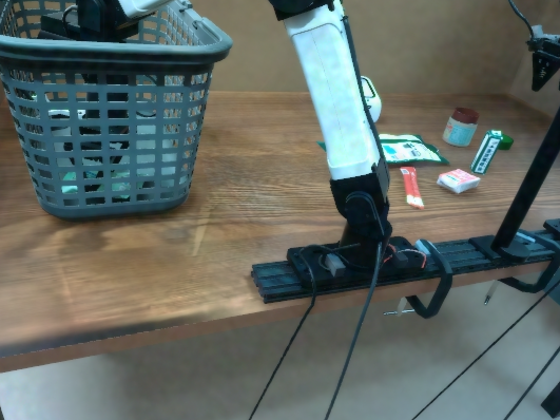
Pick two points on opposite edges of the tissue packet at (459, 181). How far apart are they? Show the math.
True size: about 6.8 cm
Edges: (442, 174), (472, 187)
Size in the image = sqrt((472 - 442)^2 + (187 - 174)^2) = 33 px
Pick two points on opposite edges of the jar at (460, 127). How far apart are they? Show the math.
True size: about 10.4 cm
Edges: (453, 146), (468, 108)
Size in the image = sqrt((468 - 453)^2 + (146 - 108)^2) = 41 px
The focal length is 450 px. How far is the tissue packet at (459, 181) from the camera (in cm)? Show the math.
Distance = focal length * true size / size in the image = 450 * 6.8 / 33 = 92.7 cm
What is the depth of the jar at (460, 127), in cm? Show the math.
Distance = focal length * true size / size in the image = 450 * 10.4 / 41 = 114.1 cm
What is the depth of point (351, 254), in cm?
61.3
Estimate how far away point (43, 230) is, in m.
0.664
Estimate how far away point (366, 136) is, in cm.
53.8
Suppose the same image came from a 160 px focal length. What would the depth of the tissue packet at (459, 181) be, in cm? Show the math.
Distance = focal length * true size / size in the image = 160 * 6.8 / 33 = 33.0 cm
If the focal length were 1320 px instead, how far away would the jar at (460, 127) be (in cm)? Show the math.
Distance = focal length * true size / size in the image = 1320 * 10.4 / 41 = 334.8 cm
